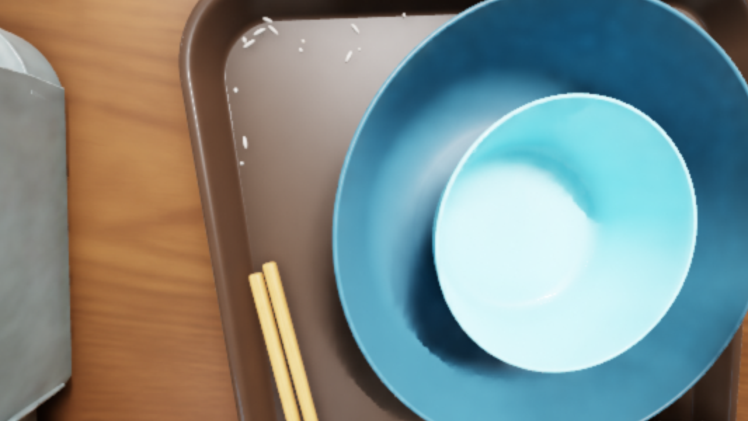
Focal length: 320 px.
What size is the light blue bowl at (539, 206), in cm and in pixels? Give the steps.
Actual span: about 12.0 cm
Opposite edges: (466, 333), (665, 133)
Span in pixels = sqrt((665 - 466)^2 + (333 - 133)^2) = 282 px
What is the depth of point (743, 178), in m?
0.154
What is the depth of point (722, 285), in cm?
16.3
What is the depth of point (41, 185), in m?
0.149
